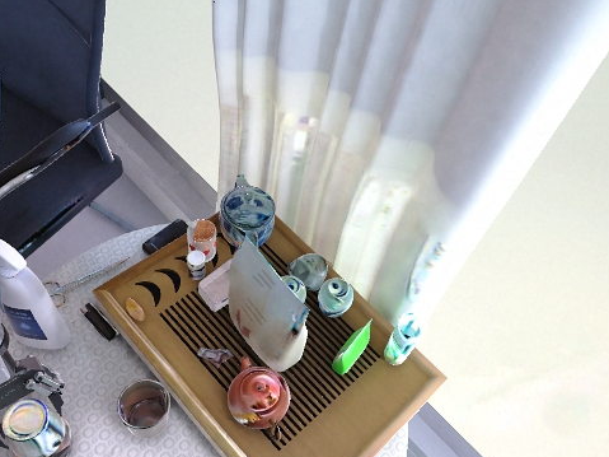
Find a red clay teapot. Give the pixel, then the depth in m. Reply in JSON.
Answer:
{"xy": [280, 409], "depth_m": 0.827}

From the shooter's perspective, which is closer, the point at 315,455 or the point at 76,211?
the point at 315,455

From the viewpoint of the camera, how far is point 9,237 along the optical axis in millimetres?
1290

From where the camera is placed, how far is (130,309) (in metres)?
0.921

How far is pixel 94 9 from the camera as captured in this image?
115.7 centimetres

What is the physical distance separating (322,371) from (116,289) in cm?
34.8

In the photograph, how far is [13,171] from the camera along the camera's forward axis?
3.740ft

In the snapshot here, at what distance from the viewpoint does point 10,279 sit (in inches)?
30.61

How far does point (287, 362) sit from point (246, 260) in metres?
0.174

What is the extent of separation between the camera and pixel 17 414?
0.769 m

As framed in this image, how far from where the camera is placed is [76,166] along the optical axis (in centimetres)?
143.2

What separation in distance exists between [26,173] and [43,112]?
433mm

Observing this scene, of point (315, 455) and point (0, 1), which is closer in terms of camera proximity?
point (315, 455)

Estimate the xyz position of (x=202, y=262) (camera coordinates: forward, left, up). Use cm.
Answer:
(94.2, 16.0, -5.4)

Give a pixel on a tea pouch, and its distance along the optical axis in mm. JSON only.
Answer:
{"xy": [251, 280], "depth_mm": 822}

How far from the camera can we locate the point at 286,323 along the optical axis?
0.800m

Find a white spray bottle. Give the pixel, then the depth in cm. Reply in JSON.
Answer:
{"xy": [31, 311], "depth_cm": 83.6}

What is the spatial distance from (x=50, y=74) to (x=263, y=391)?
939 mm

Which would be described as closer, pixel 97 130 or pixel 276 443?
pixel 276 443

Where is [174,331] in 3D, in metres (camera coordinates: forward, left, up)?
(0.942, 0.204, -0.162)

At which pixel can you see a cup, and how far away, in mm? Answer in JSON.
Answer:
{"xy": [143, 418], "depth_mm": 893}
